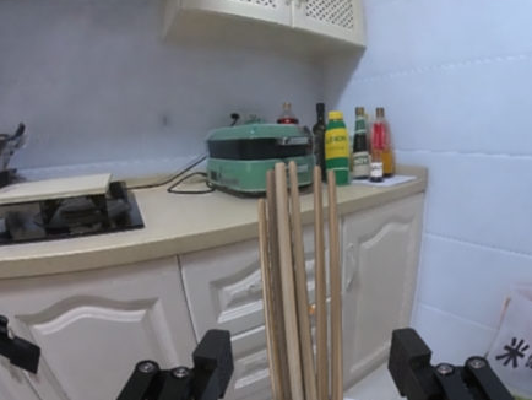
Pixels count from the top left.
Question: Quick sanity check: is the pale wooden chopstick at 281,214 closer than 10 cm to the end effector tips? Answer yes or no.
Answer: Yes.

Question: how far forward must the claw go to be level with the tan wooden chopstick at 324,389
Measure in cm. Roughly is fine.
Answer: Roughly 4 cm.

Question: I want to touch pixel 298,378. How should I move, in my own frame (cm)? Roughly is fine.
Answer: 1 cm left, then 4 cm down, then 4 cm forward.

Question: camera image wise should i go up or down to be aiming at the tan wooden chopstick at 324,389
Answer: Down.

Question: Per the end effector's camera, does it need to go up or down to point at pixel 283,242?
Answer: Up.

Question: How far away from the fingertips is pixel 318,277 (cm)? Roughly is fine.
Answer: Roughly 6 cm.

Question: Looking down the gripper's axis, how far ahead of the tips is pixel 283,242 (cm)? Roughly is fine.
Answer: Roughly 6 cm.

Question: Pixel 283,242 on the left side of the tool? Answer yes or no.
Answer: Yes.

